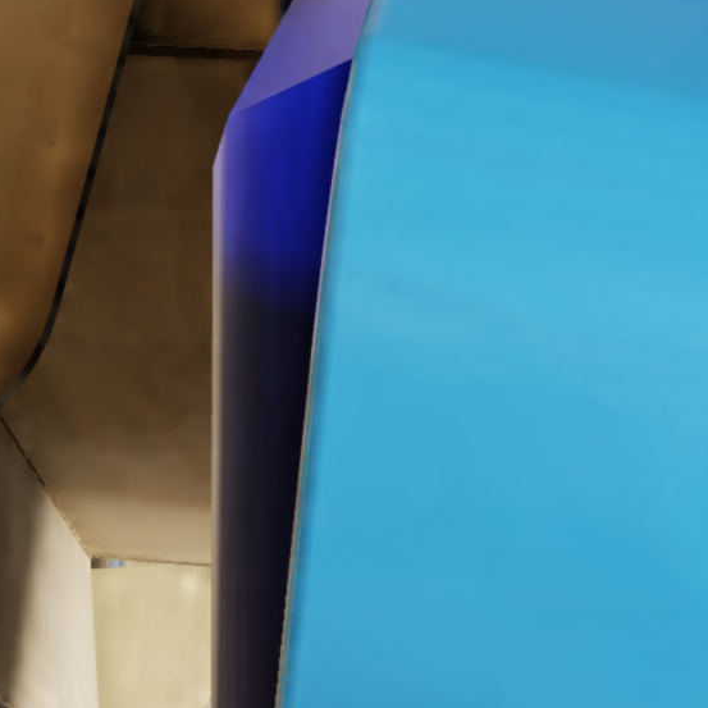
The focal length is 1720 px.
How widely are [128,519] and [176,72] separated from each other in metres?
0.224

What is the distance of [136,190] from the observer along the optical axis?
226 mm

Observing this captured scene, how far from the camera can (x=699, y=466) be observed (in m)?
0.098

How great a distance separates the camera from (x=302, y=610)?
0.102 m

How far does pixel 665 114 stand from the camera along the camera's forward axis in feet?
0.332

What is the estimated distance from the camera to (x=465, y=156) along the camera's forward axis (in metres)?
0.098

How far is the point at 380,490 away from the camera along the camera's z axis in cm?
9.9

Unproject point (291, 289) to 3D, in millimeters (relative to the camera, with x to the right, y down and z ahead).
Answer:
(-4, -4, 114)

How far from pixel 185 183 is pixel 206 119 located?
0.019 m

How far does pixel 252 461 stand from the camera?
0.119 metres

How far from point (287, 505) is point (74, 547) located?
311mm

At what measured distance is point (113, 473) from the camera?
0.365m

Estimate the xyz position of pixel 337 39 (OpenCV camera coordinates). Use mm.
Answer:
(-1, -21, 117)

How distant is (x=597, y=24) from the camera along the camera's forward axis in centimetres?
12.0

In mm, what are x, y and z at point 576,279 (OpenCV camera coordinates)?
(12, -4, 96)
